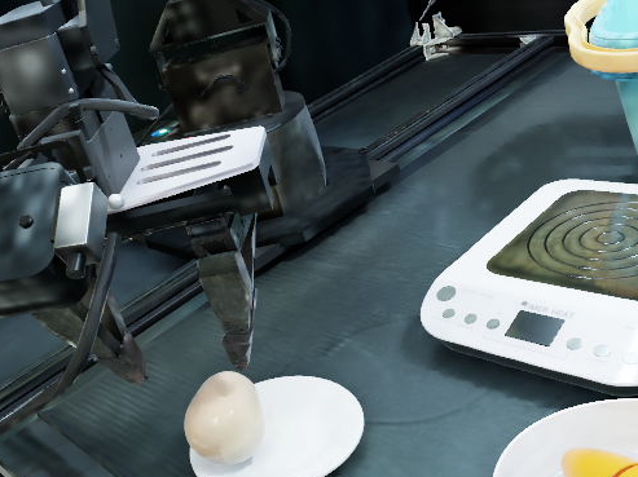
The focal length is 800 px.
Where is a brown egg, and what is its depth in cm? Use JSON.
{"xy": [218, 405], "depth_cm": 42.8}
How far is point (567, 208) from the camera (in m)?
0.525
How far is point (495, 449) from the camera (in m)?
0.407
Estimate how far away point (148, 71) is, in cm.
83.6
